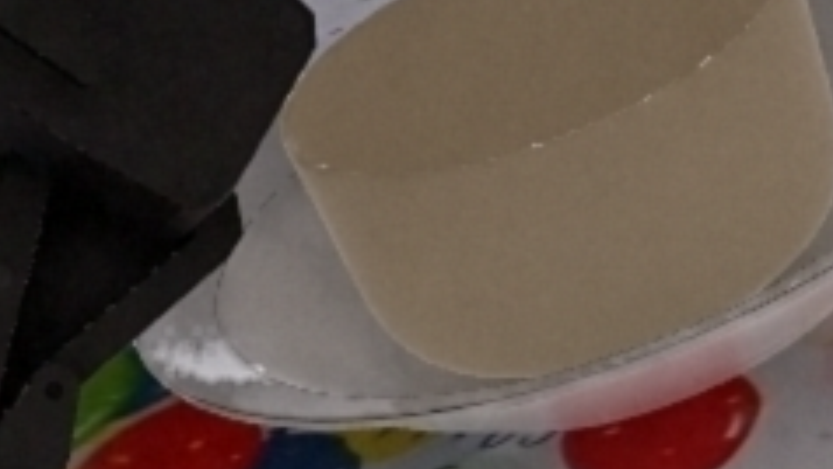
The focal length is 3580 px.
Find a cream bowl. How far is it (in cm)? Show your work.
Location: (666, 127)
Edge pixels: (326, 227), (821, 62)
Apparent size = √((821 − 326)² + (227 − 62)²) = 522 px
Real size ≈ 10.1 cm
Distance = focal length × real size / apparent size = 3580 × 10.1 / 522 = 69.3 cm
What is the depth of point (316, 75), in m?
0.733
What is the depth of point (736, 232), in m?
0.683
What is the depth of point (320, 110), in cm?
73.2
